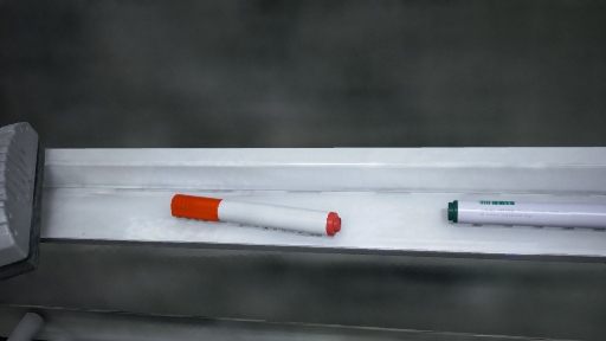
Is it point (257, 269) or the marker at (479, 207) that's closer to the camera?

the marker at (479, 207)

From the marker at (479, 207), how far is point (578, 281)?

Looks like 57.5 cm.

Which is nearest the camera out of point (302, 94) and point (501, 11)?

Closer: point (501, 11)

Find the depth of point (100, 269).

Depth: 106.2 cm.

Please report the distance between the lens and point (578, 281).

87.5 cm from the camera.

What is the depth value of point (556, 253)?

It's roughly 36.6 cm from the lens.

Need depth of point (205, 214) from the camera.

It's about 44.4 cm away.

